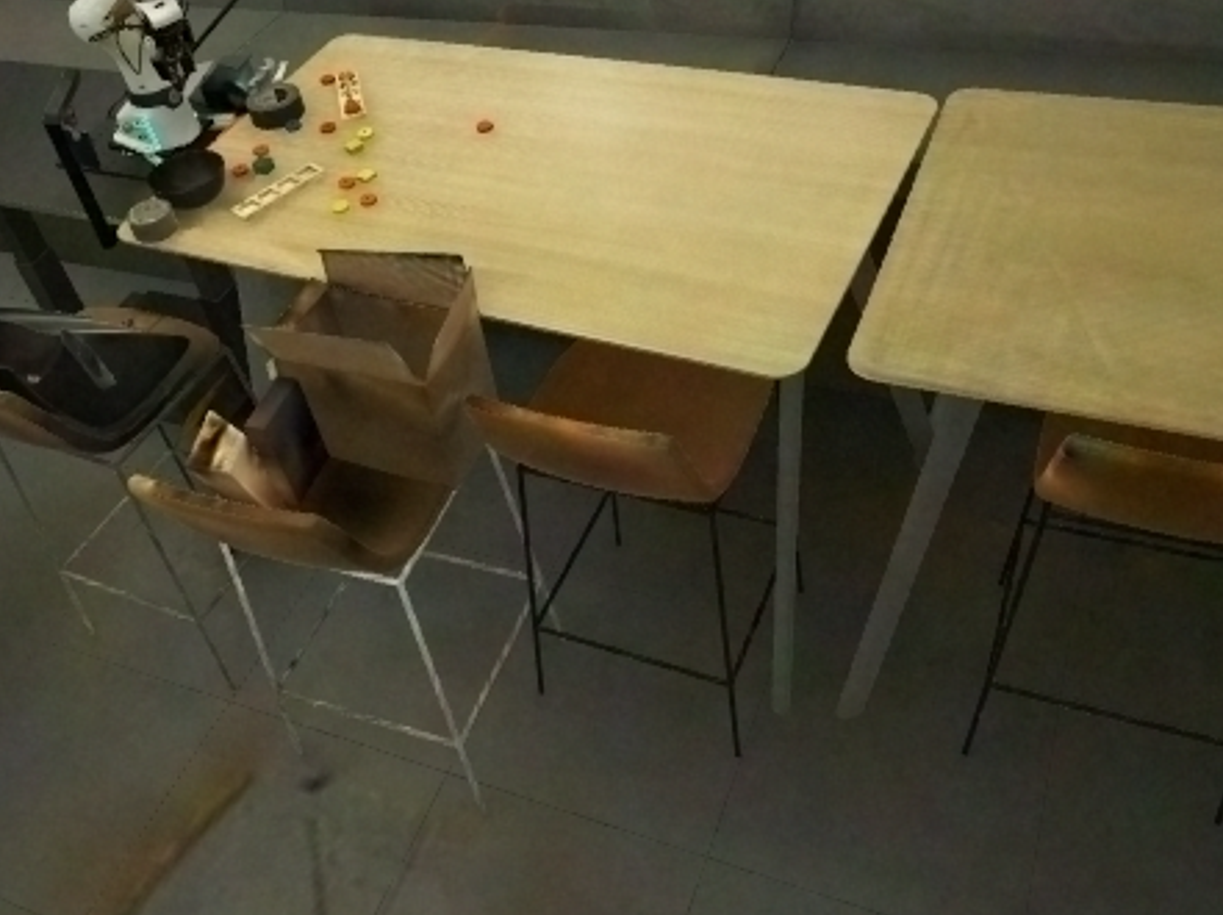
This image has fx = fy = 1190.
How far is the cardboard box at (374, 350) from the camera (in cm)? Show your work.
True size ≈ 41.8 cm
Endpoints: (275, 325), (493, 382)
Size in the image = √((493 - 275)² + (382 - 325)²) = 225 px
Depth = focal length × true size / size in the image = 1190 × 41.8 / 225 = 221.1 cm
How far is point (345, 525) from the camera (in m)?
2.199
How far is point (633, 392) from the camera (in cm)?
233.6
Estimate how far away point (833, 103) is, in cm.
245.9
